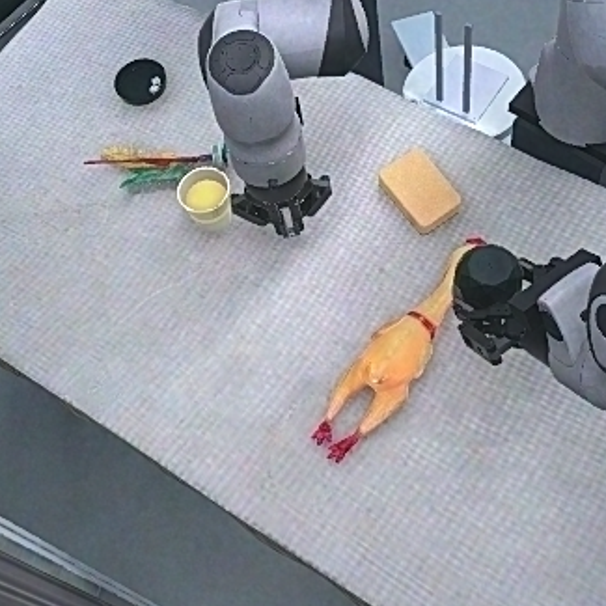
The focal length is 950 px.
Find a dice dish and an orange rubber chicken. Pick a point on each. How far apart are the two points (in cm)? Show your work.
Dice dish: at (146, 69), depth ≈ 148.5 cm
Orange rubber chicken: at (388, 355), depth ≈ 112.8 cm
Offset in the image plane ≈ 52.6 cm
Depth offset = 148.5 - 112.8 = 35.7 cm
Distance = √(offset in the image plane² + depth offset²) = √(52.6² + 35.7²) = 63.6 cm
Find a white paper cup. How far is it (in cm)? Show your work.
Location: (219, 174)
Edge pixels: (204, 168), (204, 231)
Apparent span = 231 - 168 = 63 px
True span ≈ 8.6 cm
Depth = focal length × true span / apparent span = 950 × 8.6 / 63 = 129.7 cm
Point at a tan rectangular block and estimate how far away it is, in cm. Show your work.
Location: (396, 179)
Edge pixels: (395, 161), (445, 221)
Apparent span = √((445 - 395)² + (221 - 161)²) = 78 px
True span ≈ 11.0 cm
Depth = focal length × true span / apparent span = 950 × 11.0 / 78 = 134.0 cm
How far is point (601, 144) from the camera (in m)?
1.261
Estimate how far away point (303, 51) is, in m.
1.015
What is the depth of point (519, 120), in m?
1.324
